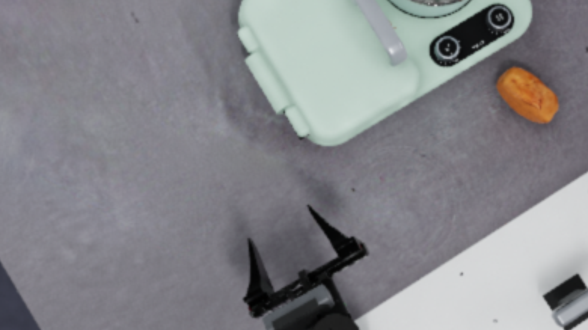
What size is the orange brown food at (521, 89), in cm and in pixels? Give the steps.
Real size ≈ 9.4 cm
Edge pixels: (504, 72), (551, 119)
Size in the image = sqrt((551 - 504)^2 + (119 - 72)^2) = 66 px
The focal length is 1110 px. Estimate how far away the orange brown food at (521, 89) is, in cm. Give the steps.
Depth = focal length * real size / size in the image = 1110 * 9.4 / 66 = 158.1 cm
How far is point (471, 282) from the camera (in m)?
1.56
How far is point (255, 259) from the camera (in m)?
1.43
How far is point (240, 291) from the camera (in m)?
1.56
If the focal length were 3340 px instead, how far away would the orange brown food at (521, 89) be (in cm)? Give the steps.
Depth = focal length * real size / size in the image = 3340 * 9.4 / 66 = 475.7 cm
